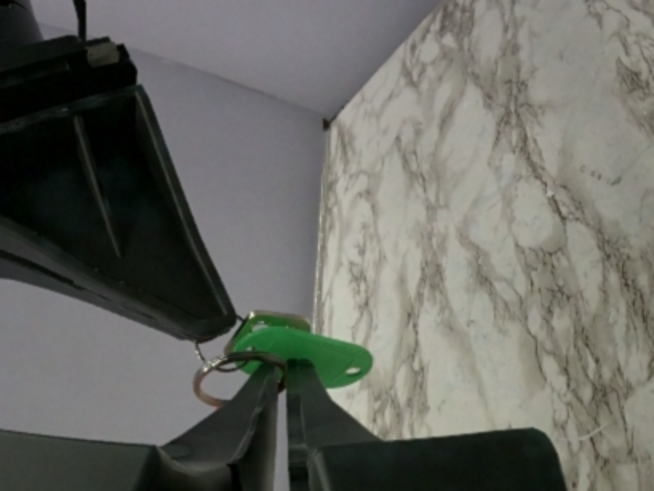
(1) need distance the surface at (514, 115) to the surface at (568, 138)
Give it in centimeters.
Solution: approx. 7.9cm
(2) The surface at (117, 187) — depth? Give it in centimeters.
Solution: approx. 14.0cm
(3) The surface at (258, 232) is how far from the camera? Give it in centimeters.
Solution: approx. 74.3cm
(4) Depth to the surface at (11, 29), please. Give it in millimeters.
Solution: approx. 138mm
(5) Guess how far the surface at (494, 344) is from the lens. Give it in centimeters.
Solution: approx. 38.1cm
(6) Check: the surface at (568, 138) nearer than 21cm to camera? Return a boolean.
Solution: false
